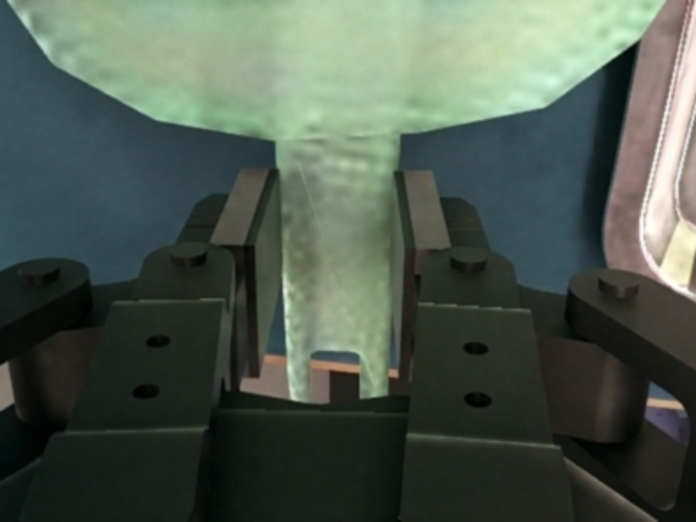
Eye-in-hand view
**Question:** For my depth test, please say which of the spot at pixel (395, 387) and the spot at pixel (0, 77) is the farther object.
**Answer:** the spot at pixel (395, 387)

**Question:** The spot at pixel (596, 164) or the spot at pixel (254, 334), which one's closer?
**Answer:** the spot at pixel (254, 334)

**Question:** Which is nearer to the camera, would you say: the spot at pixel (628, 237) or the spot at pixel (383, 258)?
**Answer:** the spot at pixel (383, 258)

